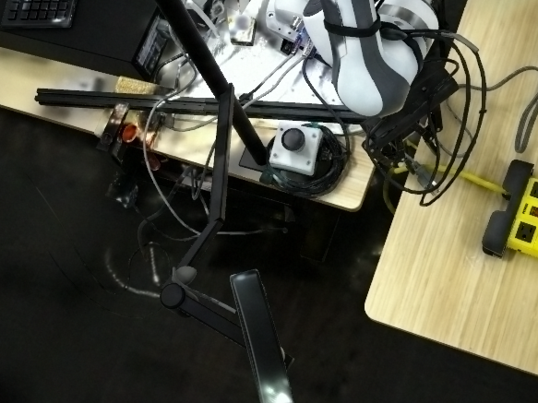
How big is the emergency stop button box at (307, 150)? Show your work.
Real size ≈ 10.2 cm
Endpoints: (273, 143), (331, 156)
Size in pixels = √((331 − 273)² + (156 − 143)²) = 59 px
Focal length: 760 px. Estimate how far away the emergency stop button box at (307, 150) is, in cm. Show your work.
Depth = focal length × real size ÷ size in pixels = 760 × 10.2 ÷ 59 = 131.4 cm
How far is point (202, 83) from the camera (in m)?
1.445
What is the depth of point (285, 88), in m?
1.414
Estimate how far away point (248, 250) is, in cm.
222.3
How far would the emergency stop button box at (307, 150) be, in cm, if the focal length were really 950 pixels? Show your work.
Depth = focal length × real size ÷ size in pixels = 950 × 10.2 ÷ 59 = 164.2 cm
